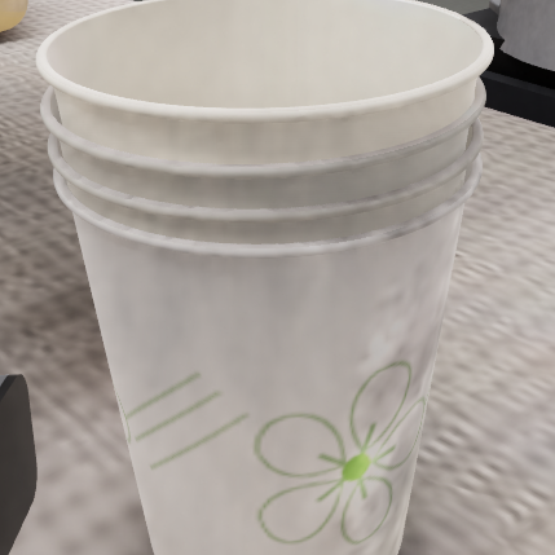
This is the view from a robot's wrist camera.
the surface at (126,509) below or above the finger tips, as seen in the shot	Below
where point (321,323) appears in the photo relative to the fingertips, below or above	Above
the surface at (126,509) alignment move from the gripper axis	Left 0.035 m; down 0.041 m
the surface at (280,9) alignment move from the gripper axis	Left 0.002 m; up 0.063 m
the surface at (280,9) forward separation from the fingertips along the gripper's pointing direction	0.040 m
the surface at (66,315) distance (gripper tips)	0.132 m
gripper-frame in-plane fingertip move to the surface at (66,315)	Left 0.064 m; down 0.026 m
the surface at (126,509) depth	0.196 m
